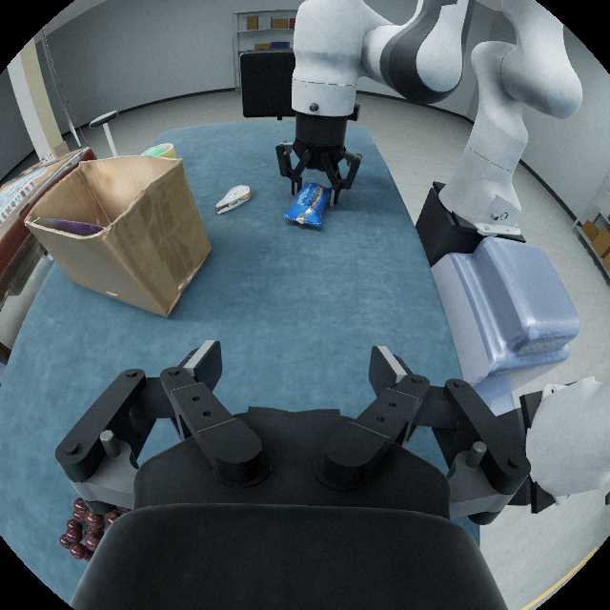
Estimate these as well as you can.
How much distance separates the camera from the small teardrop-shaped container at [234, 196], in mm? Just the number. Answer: 432
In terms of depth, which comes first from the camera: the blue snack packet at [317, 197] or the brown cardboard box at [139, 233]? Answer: brown cardboard box
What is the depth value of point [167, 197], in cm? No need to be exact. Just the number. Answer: 24
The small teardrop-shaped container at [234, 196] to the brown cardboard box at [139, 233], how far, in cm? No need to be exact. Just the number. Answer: 25
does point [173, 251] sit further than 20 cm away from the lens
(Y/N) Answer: Y
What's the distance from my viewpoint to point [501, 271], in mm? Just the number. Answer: 366
